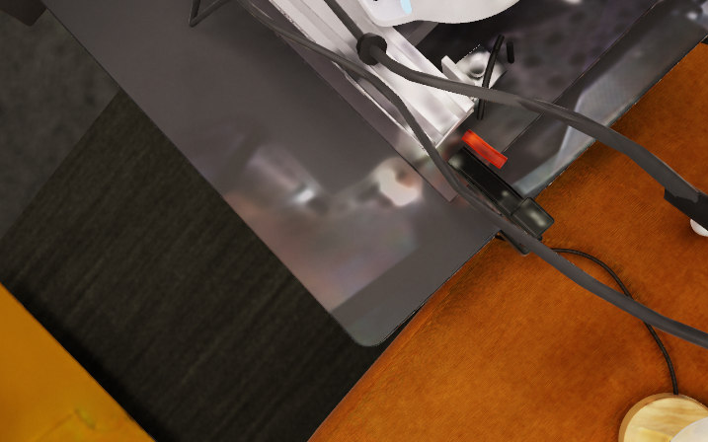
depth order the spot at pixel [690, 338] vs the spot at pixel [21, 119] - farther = The spot at pixel [21, 119]
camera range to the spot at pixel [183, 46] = 582 millimeters
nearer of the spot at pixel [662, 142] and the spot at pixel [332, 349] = The spot at pixel [662, 142]
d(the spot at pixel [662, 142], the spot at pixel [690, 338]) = 659 millimeters
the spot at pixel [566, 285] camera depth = 797 millimeters
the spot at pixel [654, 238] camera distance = 782 millimeters
